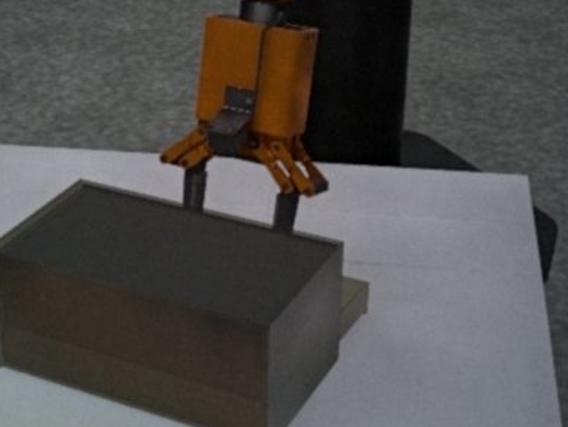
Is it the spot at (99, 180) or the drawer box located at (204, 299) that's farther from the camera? spot at (99, 180)
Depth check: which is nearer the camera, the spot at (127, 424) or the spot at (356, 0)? spot at (127, 424)
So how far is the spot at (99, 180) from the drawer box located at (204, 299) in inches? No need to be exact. 16
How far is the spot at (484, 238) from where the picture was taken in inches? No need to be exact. 45
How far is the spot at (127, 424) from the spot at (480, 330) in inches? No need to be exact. 12
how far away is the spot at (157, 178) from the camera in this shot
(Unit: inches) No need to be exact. 49
